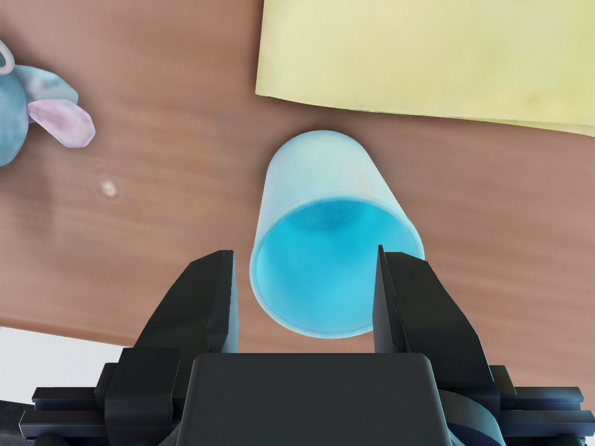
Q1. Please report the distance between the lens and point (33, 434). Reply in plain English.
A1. 10.3 centimeters.

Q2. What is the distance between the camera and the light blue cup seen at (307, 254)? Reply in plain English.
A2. It's about 21.3 centimeters away.

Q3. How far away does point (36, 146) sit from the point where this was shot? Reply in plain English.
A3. It's 21.1 centimeters away.

